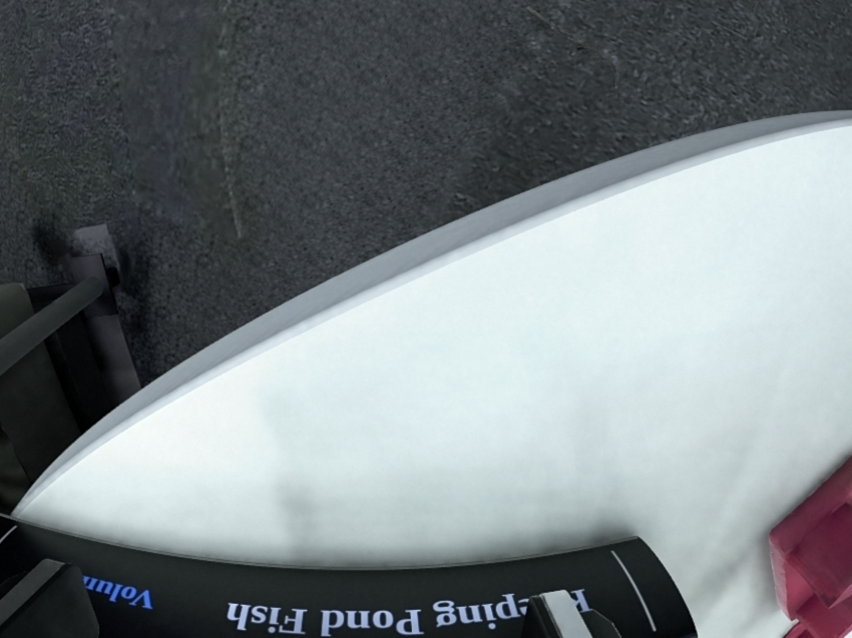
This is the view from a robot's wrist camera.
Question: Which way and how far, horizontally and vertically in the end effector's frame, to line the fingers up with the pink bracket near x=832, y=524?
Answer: right: 20.9 centimeters, then down: 4.7 centimeters

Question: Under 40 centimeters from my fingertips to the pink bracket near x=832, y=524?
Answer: yes

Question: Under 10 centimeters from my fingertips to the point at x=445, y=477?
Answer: yes

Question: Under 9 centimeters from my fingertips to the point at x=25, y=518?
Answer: no

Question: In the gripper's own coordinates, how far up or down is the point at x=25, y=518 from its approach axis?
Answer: down: 3.1 centimeters

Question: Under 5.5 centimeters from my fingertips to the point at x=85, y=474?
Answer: no

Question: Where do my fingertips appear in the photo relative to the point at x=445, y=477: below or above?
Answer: below

